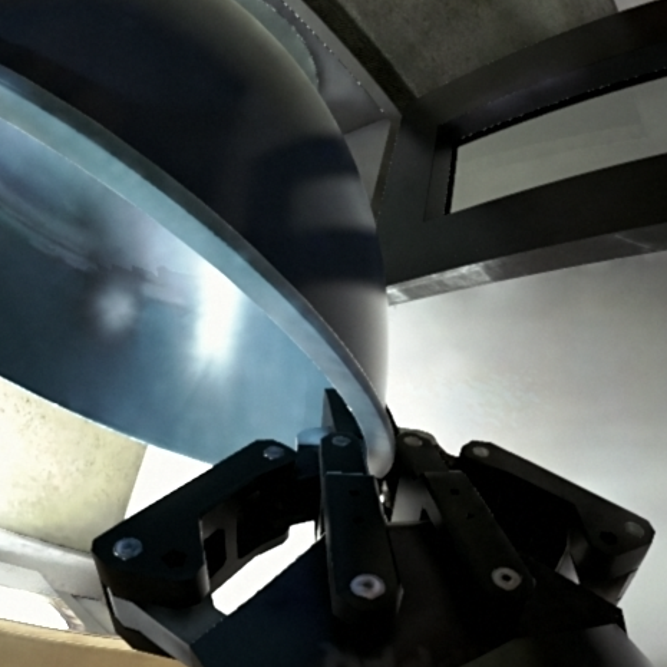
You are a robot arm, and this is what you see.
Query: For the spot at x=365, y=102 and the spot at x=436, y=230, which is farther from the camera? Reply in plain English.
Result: Of the two, the spot at x=365, y=102 and the spot at x=436, y=230, the farther is the spot at x=365, y=102.
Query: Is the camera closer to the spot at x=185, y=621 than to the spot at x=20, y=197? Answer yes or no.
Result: Yes
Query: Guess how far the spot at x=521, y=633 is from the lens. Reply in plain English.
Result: The distance from the camera to the spot at x=521, y=633 is 0.067 meters.
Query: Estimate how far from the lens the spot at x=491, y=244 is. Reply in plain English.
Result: The z-distance from the camera to the spot at x=491, y=244 is 0.302 meters.
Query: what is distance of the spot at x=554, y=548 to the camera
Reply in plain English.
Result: The spot at x=554, y=548 lies at roughly 0.111 meters from the camera.
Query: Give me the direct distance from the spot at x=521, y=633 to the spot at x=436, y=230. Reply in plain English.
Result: The real-world distance between the spot at x=521, y=633 and the spot at x=436, y=230 is approximately 0.313 meters.
